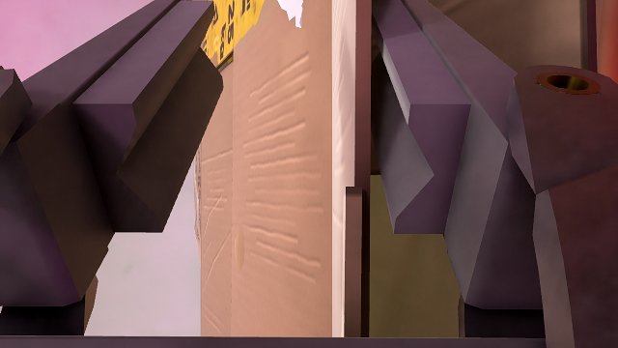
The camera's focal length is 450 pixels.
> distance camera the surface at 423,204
2.5 in.
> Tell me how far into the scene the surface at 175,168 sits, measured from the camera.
3.0 in.
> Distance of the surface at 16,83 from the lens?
1.9 in.
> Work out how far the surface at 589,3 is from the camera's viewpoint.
3.4 in.
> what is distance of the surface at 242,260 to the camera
11.4 in.
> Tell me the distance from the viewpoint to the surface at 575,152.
1.4 in.
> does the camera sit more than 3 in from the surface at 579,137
No.
